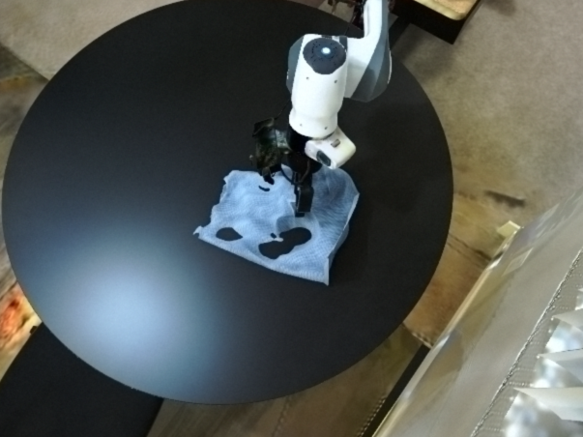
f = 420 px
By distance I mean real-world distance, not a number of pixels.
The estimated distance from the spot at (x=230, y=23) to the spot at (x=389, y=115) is 50 centimeters.
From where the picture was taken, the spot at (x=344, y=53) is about 69 centimeters away.
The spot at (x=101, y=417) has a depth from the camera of 104 centimeters.
